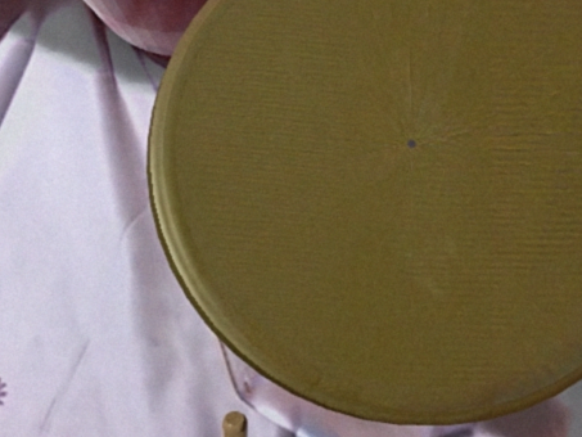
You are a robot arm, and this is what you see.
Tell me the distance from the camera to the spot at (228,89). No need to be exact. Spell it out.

ten centimetres

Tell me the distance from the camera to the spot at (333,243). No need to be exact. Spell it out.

eleven centimetres

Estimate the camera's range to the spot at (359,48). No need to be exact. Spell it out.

eleven centimetres

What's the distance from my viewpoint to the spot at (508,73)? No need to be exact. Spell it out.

eleven centimetres

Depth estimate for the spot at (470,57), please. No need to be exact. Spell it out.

eleven centimetres

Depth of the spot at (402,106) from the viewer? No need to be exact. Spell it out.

eleven centimetres

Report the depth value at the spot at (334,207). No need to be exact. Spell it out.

eleven centimetres

